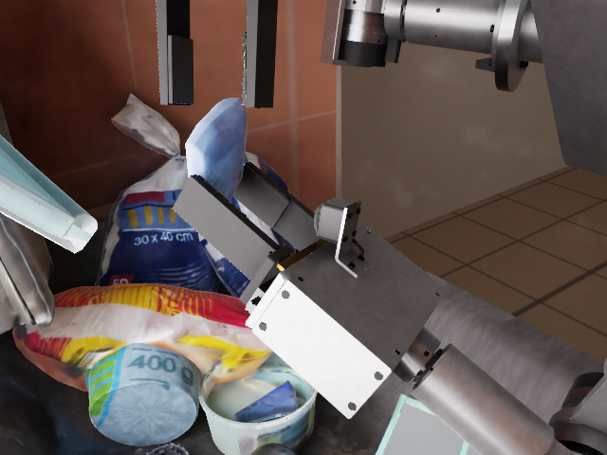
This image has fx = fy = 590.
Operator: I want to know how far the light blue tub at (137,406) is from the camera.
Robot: 604 millimetres
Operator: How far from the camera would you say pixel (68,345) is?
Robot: 629 millimetres
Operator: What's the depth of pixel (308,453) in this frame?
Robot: 629 millimetres
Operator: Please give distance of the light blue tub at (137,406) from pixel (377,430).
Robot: 258 millimetres
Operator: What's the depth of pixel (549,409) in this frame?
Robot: 562 millimetres
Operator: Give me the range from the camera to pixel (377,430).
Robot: 653 millimetres
